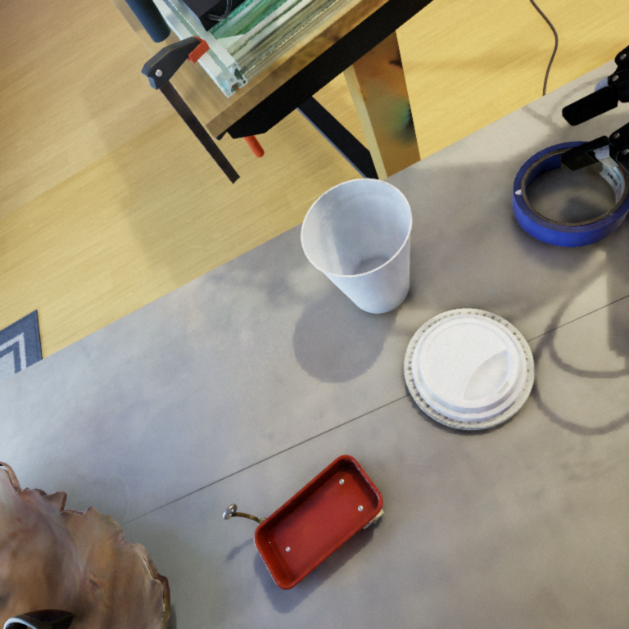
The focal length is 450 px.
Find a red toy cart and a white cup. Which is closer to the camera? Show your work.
Red toy cart: at (339, 498), depth ~ 35.3 cm
White cup: at (374, 252), depth ~ 43.7 cm
Compare the depths: 35.3 < 43.7
Answer: red toy cart
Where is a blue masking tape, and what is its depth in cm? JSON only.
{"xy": [572, 237], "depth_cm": 37.9}
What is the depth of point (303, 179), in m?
1.511
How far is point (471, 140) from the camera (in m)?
0.466
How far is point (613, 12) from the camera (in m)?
1.366
